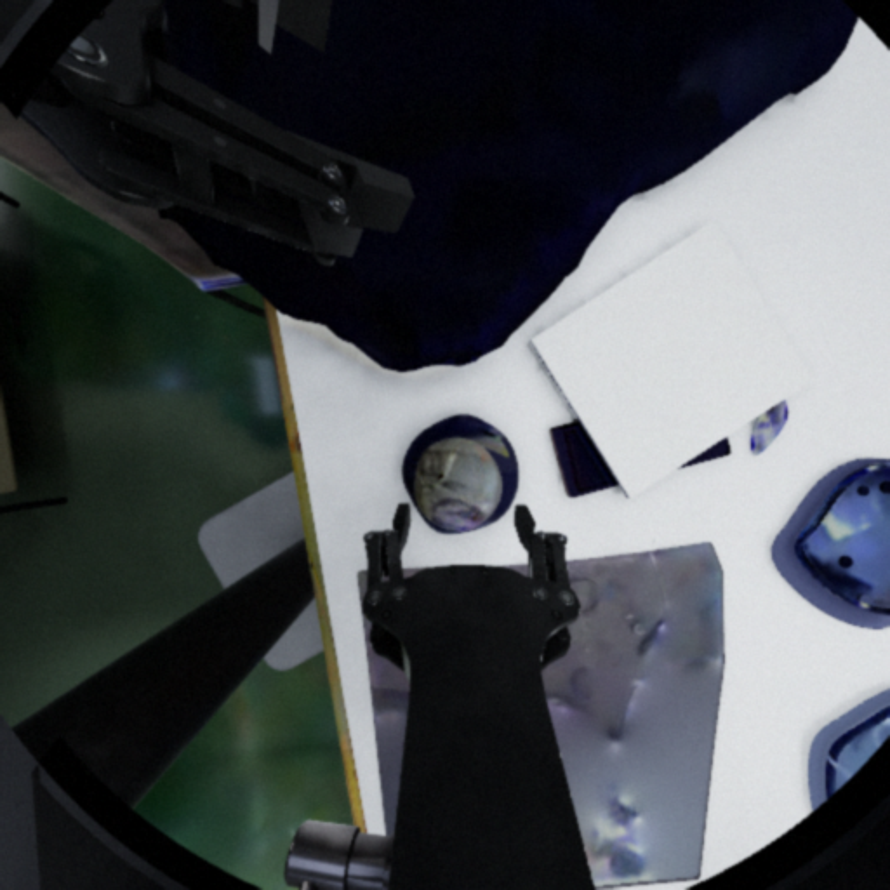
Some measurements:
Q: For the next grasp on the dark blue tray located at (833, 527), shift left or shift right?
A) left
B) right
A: B
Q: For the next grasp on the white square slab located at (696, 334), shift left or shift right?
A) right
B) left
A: A
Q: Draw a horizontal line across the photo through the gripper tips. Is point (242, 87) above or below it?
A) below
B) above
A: B
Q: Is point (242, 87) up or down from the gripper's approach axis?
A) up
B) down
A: A
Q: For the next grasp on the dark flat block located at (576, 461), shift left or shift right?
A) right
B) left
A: A
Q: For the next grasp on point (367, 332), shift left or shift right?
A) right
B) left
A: B
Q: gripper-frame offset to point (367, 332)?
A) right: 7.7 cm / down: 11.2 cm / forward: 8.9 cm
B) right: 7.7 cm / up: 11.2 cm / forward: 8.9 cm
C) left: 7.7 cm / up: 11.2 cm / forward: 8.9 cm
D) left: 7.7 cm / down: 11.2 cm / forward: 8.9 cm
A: C
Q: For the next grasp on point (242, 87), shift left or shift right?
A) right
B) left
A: B
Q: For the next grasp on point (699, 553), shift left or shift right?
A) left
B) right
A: B
